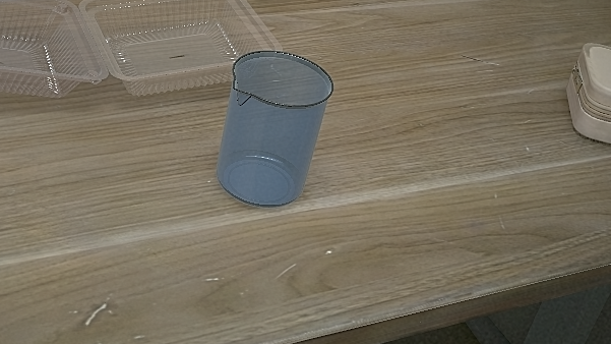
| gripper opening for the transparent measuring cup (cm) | 6.7 |
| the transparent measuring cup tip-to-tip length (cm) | 11.5 |
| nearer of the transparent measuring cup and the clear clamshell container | transparent measuring cup |
